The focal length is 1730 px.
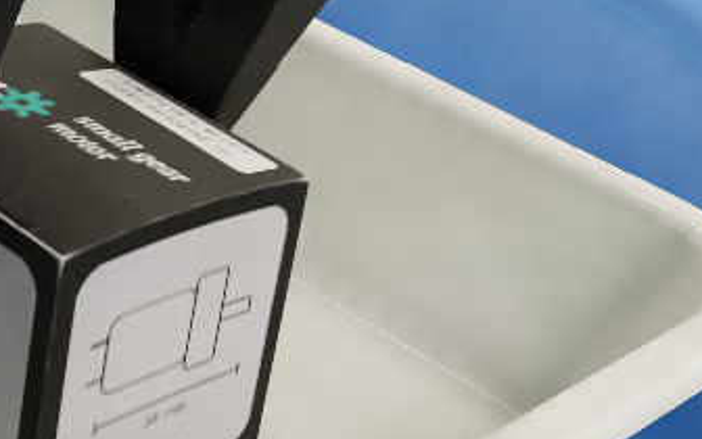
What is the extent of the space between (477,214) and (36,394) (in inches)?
4.72

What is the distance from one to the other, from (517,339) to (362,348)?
0.03 meters

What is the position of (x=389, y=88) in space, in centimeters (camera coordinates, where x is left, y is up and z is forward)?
(-0.7, 2.5, 33.0)

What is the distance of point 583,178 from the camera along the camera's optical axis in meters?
0.31

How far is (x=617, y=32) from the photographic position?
513 mm

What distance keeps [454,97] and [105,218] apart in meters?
0.12

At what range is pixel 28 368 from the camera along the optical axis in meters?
0.22

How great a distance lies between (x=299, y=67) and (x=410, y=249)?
0.145 ft

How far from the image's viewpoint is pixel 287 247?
0.25 metres

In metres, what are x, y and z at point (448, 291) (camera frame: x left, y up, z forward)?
(-0.018, -0.013, 0.319)

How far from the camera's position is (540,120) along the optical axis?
44.0cm

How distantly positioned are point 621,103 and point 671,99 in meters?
0.02

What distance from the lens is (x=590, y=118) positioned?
449 millimetres

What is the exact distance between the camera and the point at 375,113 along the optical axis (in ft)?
1.09

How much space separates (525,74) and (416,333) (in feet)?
0.53

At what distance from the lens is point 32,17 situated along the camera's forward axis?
1.237 ft

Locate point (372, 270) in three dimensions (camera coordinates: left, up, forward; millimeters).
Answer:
(-4, -10, 328)

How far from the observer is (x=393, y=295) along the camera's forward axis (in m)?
0.33
